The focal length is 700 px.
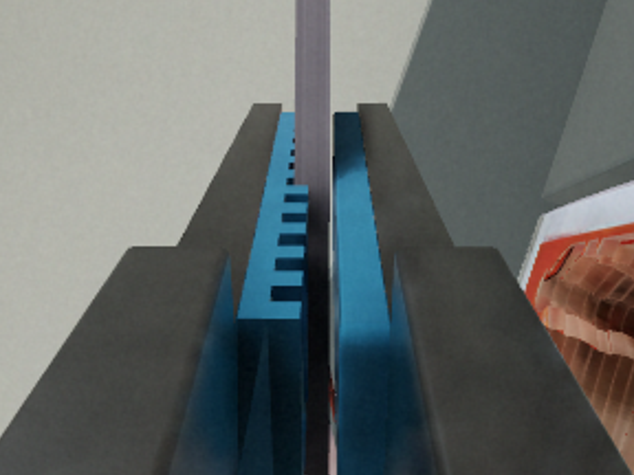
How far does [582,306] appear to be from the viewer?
575 millimetres

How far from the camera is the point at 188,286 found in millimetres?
35

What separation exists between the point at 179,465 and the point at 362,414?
2.0 cm

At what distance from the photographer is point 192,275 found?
0.036m

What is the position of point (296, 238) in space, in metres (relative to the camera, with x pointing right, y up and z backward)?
(-0.002, 0.000, -0.054)

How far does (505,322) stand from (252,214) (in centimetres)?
2.8

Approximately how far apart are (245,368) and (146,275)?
10 millimetres

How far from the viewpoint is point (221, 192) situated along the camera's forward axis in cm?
6.0

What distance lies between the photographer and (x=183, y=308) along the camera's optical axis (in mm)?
33

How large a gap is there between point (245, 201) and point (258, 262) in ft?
0.034

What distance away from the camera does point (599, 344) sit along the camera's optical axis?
1.730 ft

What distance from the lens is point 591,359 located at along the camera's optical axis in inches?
23.12

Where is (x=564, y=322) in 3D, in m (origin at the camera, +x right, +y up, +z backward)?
(0.185, -0.064, -0.530)

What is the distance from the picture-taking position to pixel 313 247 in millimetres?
63

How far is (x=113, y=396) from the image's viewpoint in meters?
0.027

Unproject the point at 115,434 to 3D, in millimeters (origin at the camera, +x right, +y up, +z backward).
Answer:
(-7, -7, -25)

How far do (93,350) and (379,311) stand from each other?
0.019 m
